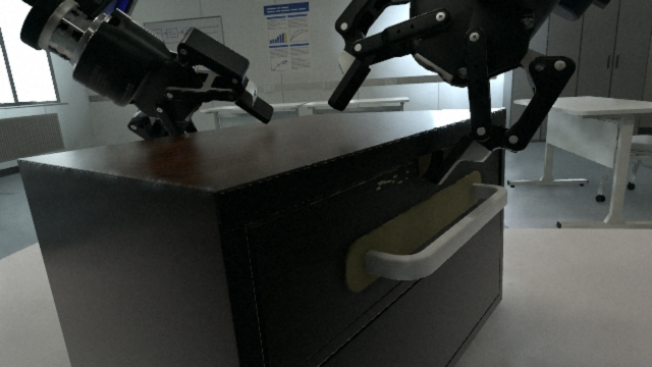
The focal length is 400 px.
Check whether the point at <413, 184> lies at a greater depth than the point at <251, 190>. Yes.
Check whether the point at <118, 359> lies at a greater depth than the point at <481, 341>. No.
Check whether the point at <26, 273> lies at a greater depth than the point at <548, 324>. Yes.
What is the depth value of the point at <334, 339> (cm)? The point at <334, 339> sits about 20.4 centimetres away.
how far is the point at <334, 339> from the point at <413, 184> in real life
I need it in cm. Just about 10.8 centimetres.
